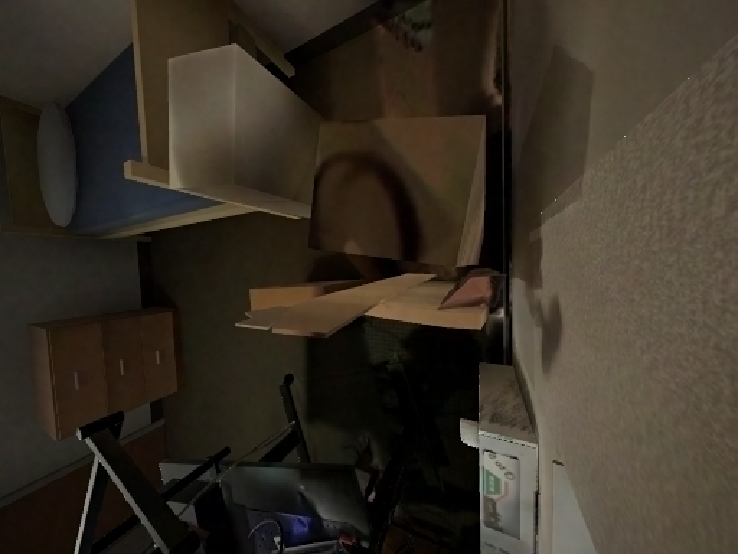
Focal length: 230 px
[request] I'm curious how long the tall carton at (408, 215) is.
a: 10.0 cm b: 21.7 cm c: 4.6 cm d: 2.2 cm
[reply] b
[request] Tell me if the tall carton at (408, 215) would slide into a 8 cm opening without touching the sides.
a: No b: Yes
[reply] a
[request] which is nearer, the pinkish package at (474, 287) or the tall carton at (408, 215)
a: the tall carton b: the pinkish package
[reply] a
